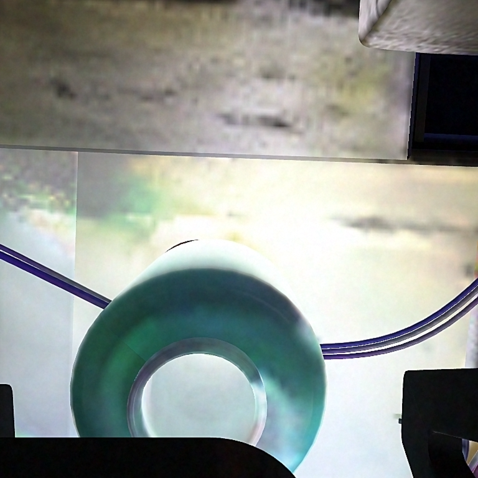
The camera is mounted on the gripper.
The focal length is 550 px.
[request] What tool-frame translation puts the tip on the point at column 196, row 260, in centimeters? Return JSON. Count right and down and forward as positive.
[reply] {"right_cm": -0.3, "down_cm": -2.7, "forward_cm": 1.5}
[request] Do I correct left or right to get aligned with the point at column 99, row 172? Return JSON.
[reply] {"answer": "left"}
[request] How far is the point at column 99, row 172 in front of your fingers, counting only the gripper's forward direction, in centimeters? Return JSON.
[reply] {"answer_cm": 6.8}
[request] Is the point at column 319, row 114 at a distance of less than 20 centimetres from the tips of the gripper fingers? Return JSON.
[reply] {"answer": true}
